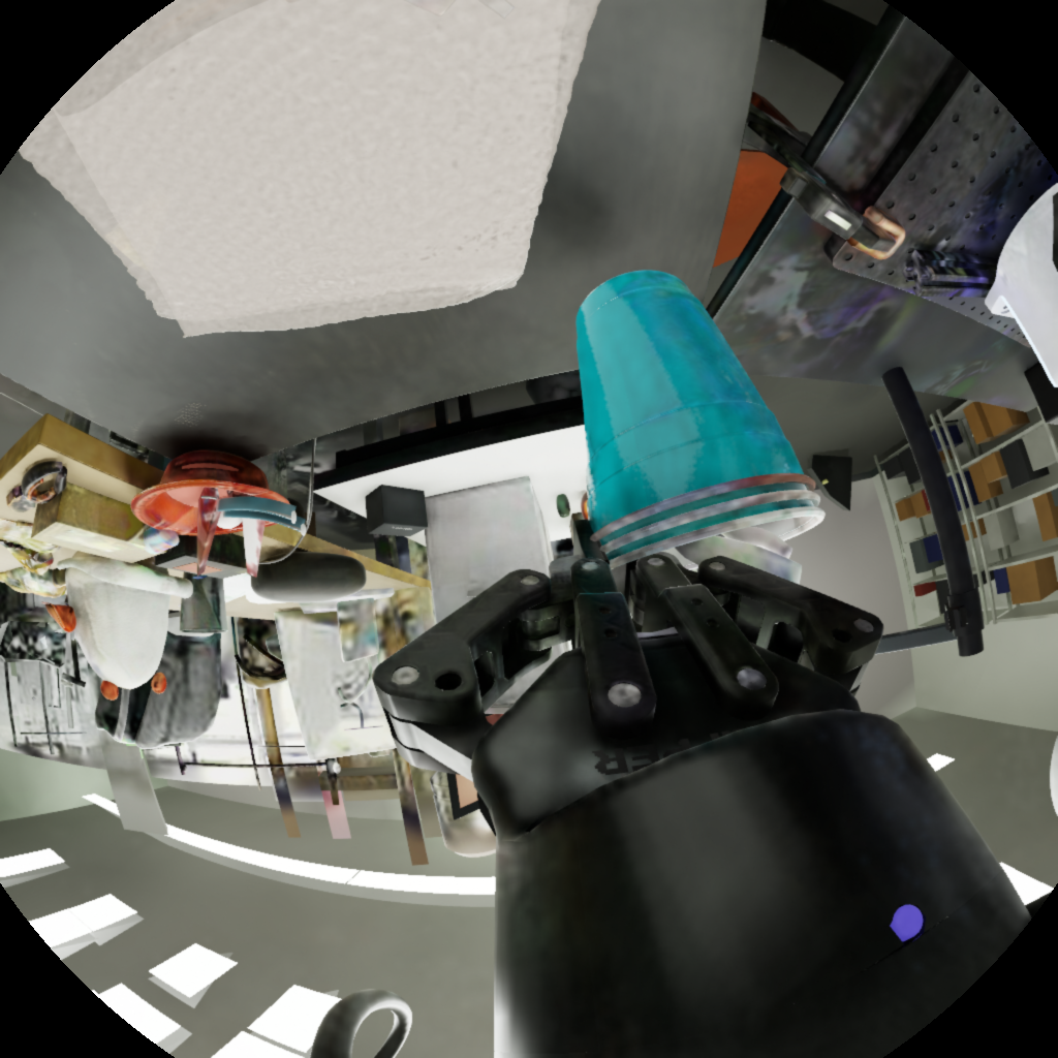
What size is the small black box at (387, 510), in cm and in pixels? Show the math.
True span ~ 11.3 cm
Edge pixels: (365, 510), (426, 510)
Apparent span = 426 - 365 = 61 px
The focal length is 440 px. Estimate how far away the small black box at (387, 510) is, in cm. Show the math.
Depth = focal length * true span / apparent span = 440 * 11.3 / 61 = 81.5 cm
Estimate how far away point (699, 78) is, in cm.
10.9
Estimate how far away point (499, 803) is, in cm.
6.2
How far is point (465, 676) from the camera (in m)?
0.087
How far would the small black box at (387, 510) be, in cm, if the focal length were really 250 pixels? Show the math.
Depth = focal length * true span / apparent span = 250 * 11.3 / 61 = 46.3 cm
